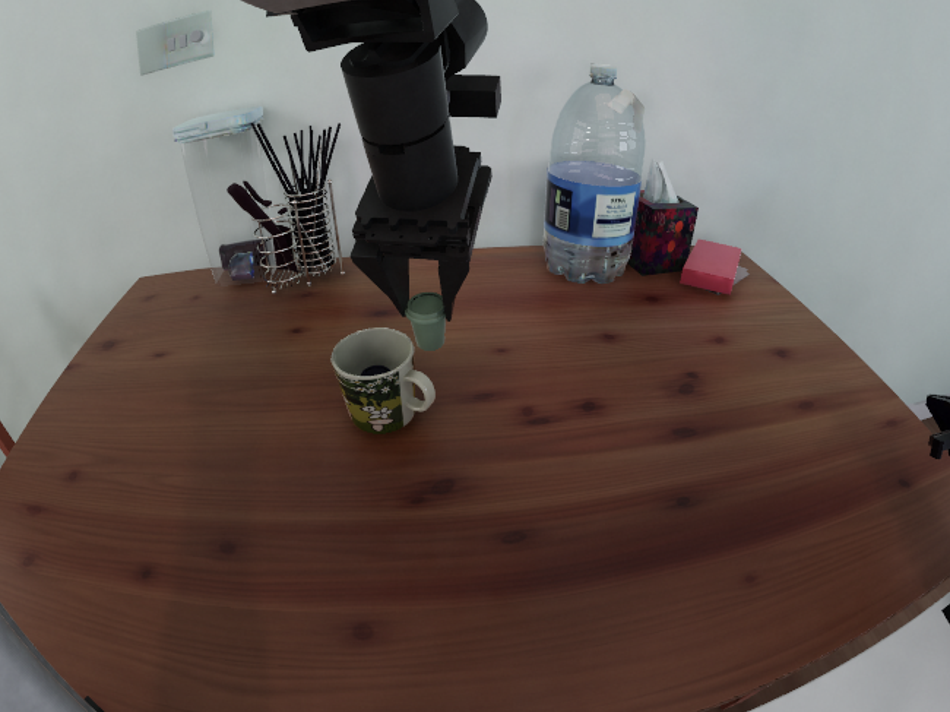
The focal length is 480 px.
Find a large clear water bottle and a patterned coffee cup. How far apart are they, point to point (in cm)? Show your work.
Large clear water bottle: at (598, 161), depth ≈ 61.9 cm
Patterned coffee cup: at (390, 395), depth ≈ 43.2 cm
Gap across the image ≈ 37.2 cm
Depth gap = 61.9 - 43.2 = 18.7 cm
Straight-line distance = √(gap across the image² + depth gap²) = √(37.2² + 18.7²) = 41.6 cm
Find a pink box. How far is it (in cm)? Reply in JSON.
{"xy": [716, 259], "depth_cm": 76.2}
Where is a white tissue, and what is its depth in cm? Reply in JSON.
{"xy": [661, 193], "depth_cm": 74.3}
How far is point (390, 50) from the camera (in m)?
0.220
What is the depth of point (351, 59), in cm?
22.1
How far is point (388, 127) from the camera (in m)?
0.245
